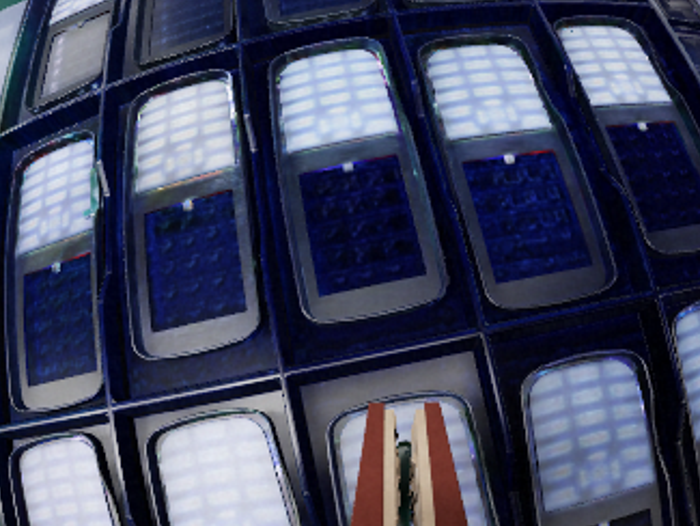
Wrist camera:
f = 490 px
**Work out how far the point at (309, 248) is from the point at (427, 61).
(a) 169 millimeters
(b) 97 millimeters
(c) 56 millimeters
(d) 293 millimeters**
b

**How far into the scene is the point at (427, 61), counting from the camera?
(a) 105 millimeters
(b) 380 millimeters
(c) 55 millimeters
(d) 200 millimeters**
d

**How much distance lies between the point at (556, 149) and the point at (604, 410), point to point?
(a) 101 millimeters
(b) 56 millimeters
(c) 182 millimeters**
a

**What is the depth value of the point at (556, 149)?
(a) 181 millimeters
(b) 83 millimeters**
a

